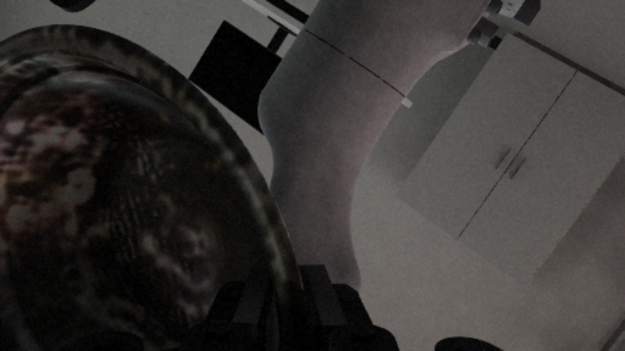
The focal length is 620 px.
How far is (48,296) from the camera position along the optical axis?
8.16 inches

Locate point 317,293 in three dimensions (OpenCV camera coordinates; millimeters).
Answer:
(1, 26, 135)

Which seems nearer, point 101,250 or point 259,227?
point 259,227

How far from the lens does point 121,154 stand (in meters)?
0.20

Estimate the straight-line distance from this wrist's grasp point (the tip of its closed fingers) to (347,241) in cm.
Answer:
38.9

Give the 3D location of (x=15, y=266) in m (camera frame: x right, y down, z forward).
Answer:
(-0.097, 0.030, 0.202)

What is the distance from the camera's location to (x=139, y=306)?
21.1 centimetres

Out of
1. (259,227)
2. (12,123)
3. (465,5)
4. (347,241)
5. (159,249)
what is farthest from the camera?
(347,241)

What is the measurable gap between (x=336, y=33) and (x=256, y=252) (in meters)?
0.35

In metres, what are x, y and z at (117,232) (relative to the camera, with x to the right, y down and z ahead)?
(-0.066, 0.019, 0.210)

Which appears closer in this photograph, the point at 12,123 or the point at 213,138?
the point at 213,138

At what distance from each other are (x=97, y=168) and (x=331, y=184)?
329 millimetres

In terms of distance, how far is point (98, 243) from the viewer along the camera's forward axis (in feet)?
0.70

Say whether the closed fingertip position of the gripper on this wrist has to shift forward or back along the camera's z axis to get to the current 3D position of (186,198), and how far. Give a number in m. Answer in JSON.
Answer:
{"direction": "forward", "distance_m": 0.041}

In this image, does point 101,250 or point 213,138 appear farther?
point 101,250

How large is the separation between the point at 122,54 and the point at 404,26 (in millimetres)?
387

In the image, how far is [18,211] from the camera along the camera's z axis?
0.20m

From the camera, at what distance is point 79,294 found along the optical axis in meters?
0.21

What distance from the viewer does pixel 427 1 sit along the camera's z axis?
49.1 centimetres

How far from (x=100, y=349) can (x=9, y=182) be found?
4.41 inches

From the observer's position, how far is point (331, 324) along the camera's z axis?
120mm

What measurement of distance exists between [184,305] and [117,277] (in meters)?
0.03

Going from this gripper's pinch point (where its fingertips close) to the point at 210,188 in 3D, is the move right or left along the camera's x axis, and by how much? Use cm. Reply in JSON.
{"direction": "left", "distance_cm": 2.5}

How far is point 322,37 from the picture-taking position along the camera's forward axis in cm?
50.8

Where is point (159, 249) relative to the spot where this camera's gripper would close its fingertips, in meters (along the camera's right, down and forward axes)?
(-0.044, -0.009, 0.052)

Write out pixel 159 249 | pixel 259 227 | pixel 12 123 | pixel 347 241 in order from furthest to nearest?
pixel 347 241
pixel 159 249
pixel 12 123
pixel 259 227

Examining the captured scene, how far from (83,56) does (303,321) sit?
0.08 m
